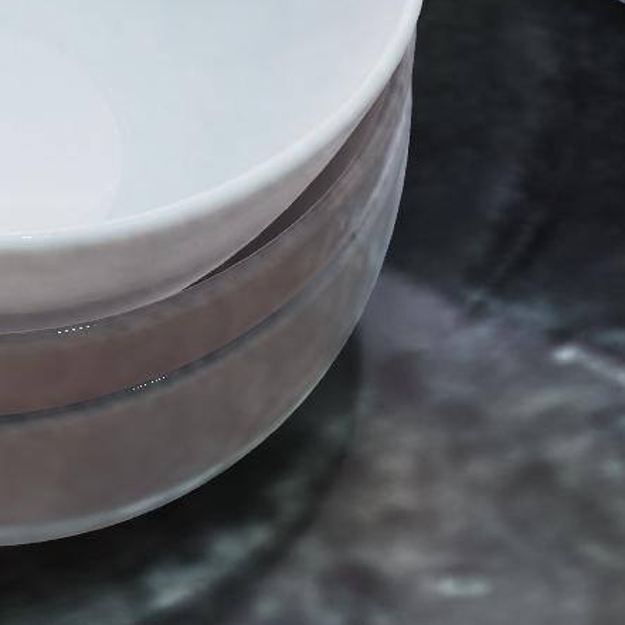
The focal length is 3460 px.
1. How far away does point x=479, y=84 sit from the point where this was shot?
63.6cm
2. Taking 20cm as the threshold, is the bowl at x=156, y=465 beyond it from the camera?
Yes
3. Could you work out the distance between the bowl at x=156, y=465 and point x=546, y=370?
9.4cm
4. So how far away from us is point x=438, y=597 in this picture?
56.2cm
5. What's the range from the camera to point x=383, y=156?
52.3cm
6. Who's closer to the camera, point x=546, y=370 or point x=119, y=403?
Point x=119, y=403
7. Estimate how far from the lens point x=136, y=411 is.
51.0cm
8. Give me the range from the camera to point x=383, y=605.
56.1cm
